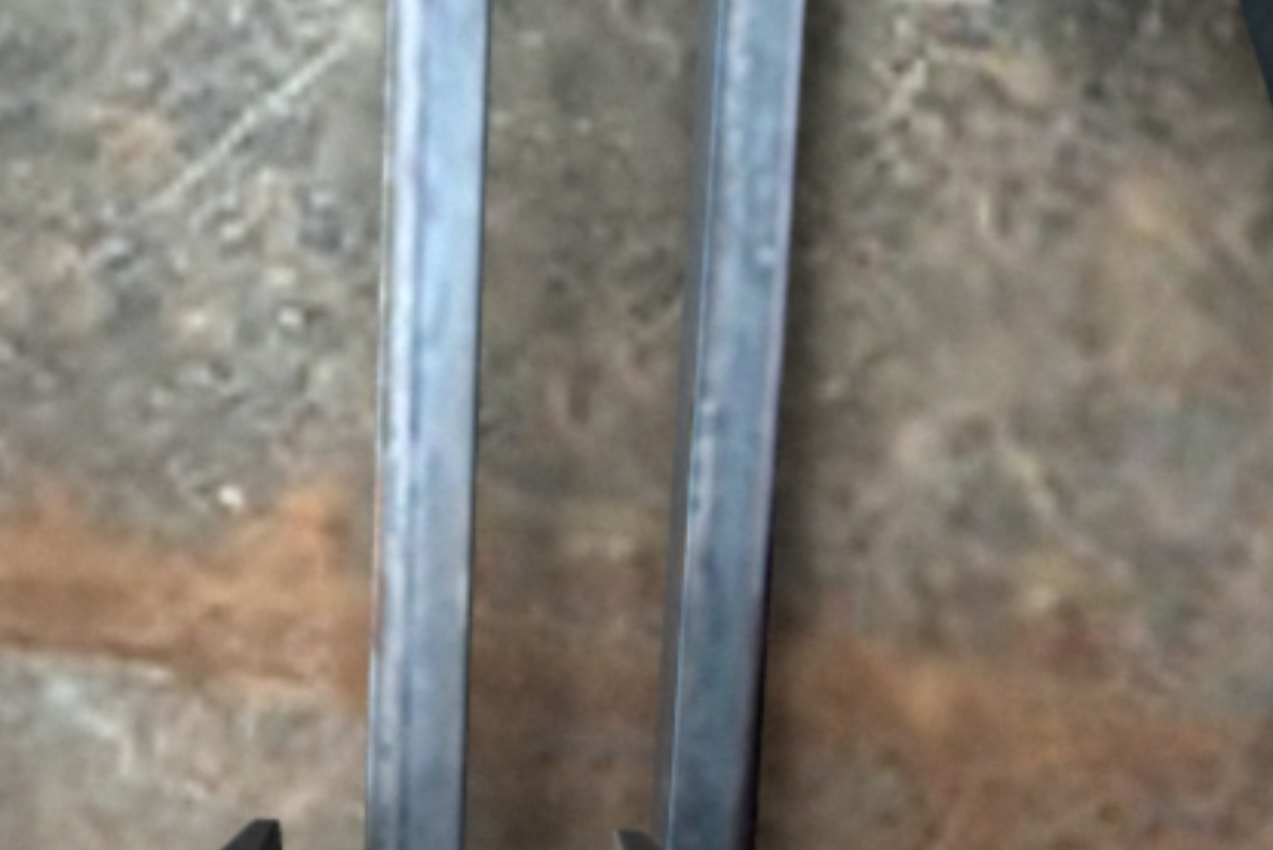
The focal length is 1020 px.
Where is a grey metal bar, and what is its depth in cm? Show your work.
Pixel: (449, 75)
Edges: (374, 483), (474, 486)
Size in the image = sqrt((474 - 374)^2 + (486 - 483)^2) = 100 px
Physical size: about 1.1 cm
Depth = focal length * physical size / size in the image = 1020 * 1.1 / 100 = 11.2 cm
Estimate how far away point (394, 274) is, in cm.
10.7
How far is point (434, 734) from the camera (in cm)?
11.0
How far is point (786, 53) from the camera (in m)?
0.124
